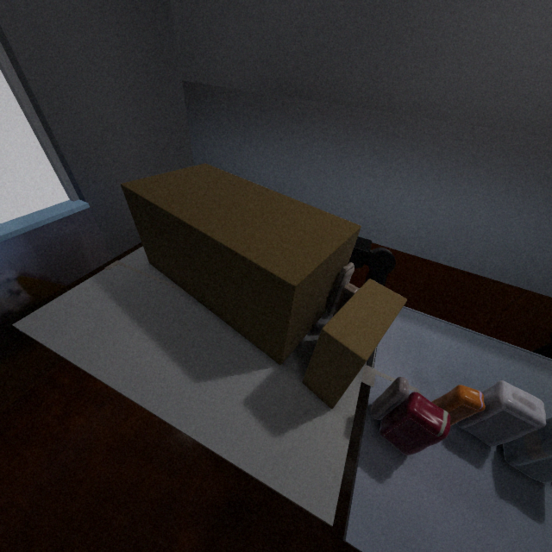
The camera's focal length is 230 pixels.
Tell me which of the box @ 379,408 and the point at 94,486 is more distant from the lens.

the point at 94,486

which is deeper the small carton @ 341,349 or the large carton @ 228,227

the large carton

Now determine: the point at 449,3 or the point at 63,439, which is farther from the camera?

the point at 63,439

how far is the point at 551,155 from the large carton @ 228,227 in real life
In meters, please.

about 1.90 m

How far away from the viewer does the point at 153,219 sit? In meters, please.

about 0.64 m

